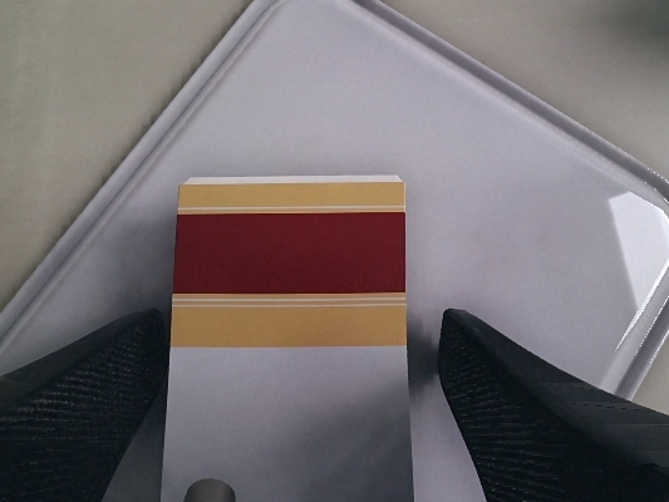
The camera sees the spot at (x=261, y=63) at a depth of 136 millimetres.
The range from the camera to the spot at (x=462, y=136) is 133 millimetres.
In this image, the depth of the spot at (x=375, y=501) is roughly 88 millimetres.
